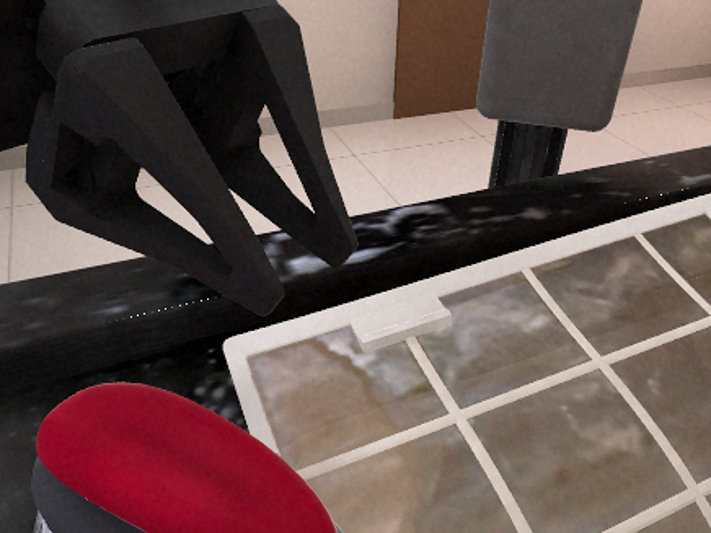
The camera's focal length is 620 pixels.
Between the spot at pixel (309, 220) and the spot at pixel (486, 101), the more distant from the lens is the spot at pixel (486, 101).
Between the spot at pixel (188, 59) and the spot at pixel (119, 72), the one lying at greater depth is the spot at pixel (188, 59).
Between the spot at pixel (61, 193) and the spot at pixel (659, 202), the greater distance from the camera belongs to the spot at pixel (659, 202).
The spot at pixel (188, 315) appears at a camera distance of 30.0 cm.
